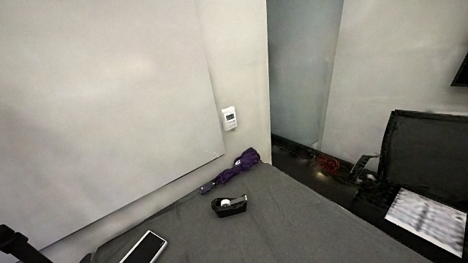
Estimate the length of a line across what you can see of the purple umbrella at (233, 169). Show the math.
True span: about 42.3 cm
Edge pixels: (201, 193), (257, 152)
Apparent span = sqrt((257 - 201)^2 + (193 - 152)^2) = 69 px
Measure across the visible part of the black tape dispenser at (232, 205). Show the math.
True span: about 14.7 cm
Edge pixels: (212, 209), (247, 203)
Apparent span = sqrt((247 - 212)^2 + (209 - 203)^2) = 36 px
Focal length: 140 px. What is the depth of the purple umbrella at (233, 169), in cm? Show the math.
Depth = focal length * true span / apparent span = 140 * 42.3 / 69 = 85.8 cm
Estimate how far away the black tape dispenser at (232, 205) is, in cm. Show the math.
Depth = focal length * true span / apparent span = 140 * 14.7 / 36 = 57.2 cm
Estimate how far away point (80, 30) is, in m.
0.383
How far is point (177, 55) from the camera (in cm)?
53.5
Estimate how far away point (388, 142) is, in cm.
85.8
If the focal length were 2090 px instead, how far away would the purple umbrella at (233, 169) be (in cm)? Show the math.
Depth = focal length * true span / apparent span = 2090 * 42.3 / 69 = 1281.3 cm
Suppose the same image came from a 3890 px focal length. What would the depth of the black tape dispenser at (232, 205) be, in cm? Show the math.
Depth = focal length * true span / apparent span = 3890 * 14.7 / 36 = 1588.4 cm
